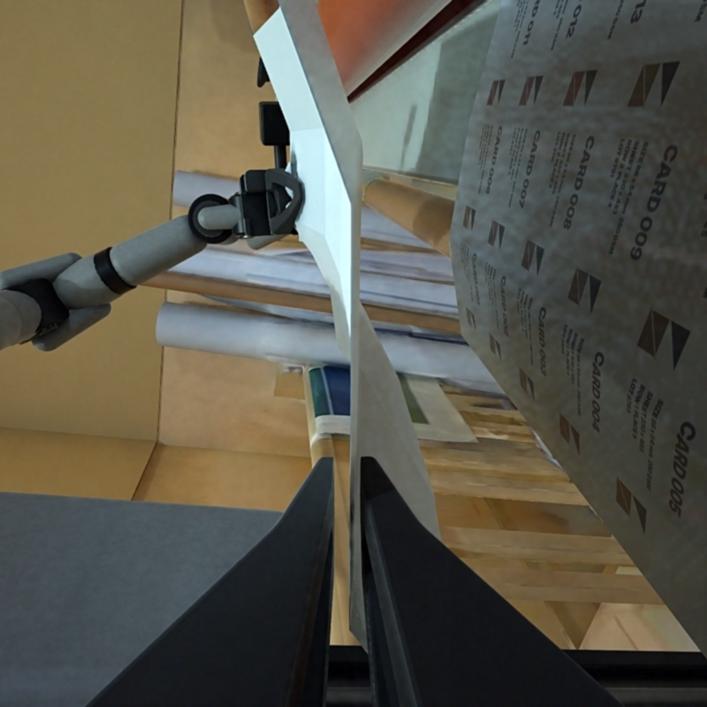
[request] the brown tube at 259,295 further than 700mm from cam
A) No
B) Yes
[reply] B)
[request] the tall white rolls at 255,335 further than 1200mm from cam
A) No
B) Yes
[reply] B)
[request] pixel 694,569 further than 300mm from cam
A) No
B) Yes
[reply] A)
